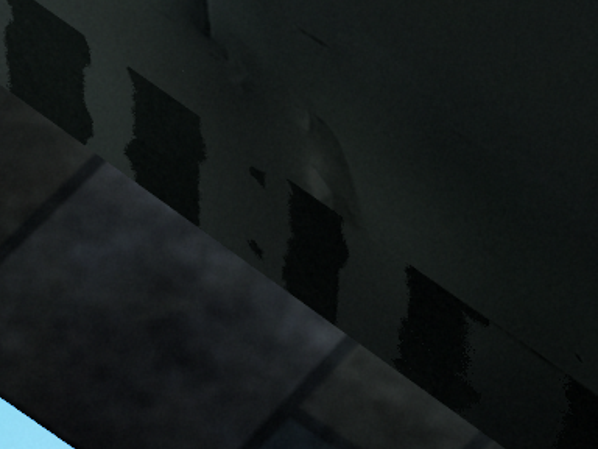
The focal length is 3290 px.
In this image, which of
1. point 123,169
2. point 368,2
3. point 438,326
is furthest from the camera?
point 123,169

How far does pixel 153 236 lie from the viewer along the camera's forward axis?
2.341 m

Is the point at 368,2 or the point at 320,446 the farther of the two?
the point at 320,446

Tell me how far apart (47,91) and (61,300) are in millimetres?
165

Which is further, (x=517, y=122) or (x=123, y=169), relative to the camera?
(x=123, y=169)

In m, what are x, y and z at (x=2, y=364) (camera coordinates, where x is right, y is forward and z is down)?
(-0.205, 2.272, 0.096)

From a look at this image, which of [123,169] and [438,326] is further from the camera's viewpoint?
[123,169]

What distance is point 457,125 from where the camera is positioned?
2.030 meters

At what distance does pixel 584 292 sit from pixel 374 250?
195 millimetres

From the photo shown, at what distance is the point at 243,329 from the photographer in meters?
2.296

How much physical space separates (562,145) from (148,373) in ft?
1.411

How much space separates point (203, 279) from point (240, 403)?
107 millimetres

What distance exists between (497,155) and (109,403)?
0.383 metres

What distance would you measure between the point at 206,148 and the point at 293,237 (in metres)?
0.086

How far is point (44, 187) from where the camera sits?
2.363 meters

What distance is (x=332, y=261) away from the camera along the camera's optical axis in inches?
88.35

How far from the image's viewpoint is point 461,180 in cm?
206.6

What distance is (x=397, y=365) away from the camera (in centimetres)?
227.4

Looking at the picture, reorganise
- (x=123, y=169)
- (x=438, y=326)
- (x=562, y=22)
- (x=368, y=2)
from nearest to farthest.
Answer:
(x=562, y=22)
(x=368, y=2)
(x=438, y=326)
(x=123, y=169)

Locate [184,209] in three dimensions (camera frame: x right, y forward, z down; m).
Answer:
(-0.082, 2.344, -0.011)

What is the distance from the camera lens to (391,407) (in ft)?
7.419

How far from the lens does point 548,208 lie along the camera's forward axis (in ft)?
6.619

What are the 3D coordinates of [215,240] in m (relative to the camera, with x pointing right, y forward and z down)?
(-0.059, 2.340, 0.012)
